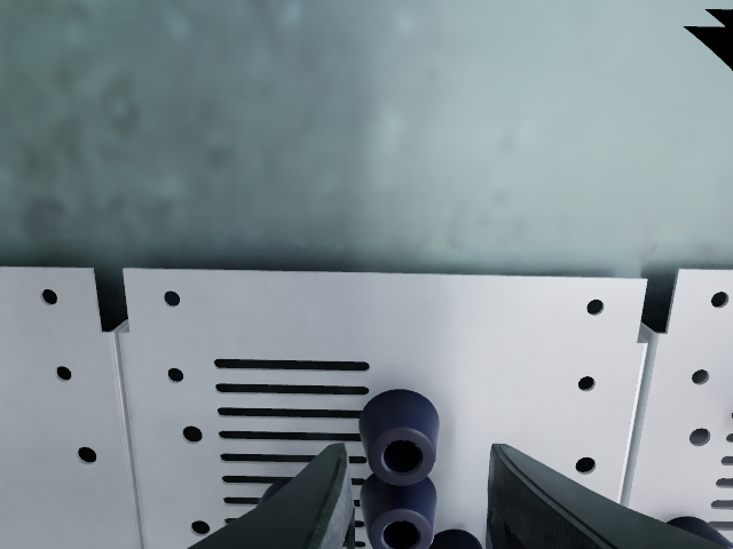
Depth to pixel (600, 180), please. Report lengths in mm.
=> From the viewpoint of this photo, pixel (600, 180) is 115 mm away.
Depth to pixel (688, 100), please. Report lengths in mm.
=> From the viewpoint of this photo, pixel (688, 100) is 110 mm away.
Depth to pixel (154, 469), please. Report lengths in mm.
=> From the viewpoint of this photo, pixel (154, 469) is 125 mm away.
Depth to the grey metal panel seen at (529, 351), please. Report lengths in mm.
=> From the viewpoint of this photo, the grey metal panel seen at (529, 351) is 116 mm away.
